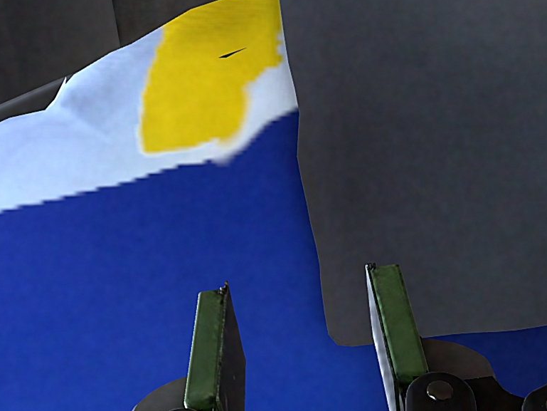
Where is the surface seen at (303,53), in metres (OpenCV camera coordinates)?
(0.009, -0.044, 0.186)

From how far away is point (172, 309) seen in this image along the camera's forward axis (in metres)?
0.239

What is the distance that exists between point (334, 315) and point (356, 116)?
75 mm

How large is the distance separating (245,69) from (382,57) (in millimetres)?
41

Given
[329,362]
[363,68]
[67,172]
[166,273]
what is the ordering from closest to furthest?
[363,68]
[67,172]
[166,273]
[329,362]

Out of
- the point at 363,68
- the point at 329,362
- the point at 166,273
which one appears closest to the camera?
the point at 363,68

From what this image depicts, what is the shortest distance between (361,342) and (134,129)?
0.363 ft

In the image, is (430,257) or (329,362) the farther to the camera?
(329,362)

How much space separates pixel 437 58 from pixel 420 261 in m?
0.071

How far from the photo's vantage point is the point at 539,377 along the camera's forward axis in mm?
258

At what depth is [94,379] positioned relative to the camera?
0.254 meters

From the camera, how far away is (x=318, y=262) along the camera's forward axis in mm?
230

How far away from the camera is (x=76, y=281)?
23.2cm

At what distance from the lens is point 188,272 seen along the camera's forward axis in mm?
231

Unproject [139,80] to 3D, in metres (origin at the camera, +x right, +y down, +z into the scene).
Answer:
(-0.040, -0.038, 0.196)

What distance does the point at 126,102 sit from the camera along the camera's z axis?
0.654 feet

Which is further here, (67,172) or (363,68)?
(67,172)

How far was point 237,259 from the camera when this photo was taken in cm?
22.9

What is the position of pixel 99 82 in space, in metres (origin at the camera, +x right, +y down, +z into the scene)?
(-0.053, -0.037, 0.196)

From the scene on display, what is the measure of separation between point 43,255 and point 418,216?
0.415ft

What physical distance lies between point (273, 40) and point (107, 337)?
0.126 m

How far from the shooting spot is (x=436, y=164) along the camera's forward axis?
0.204 metres
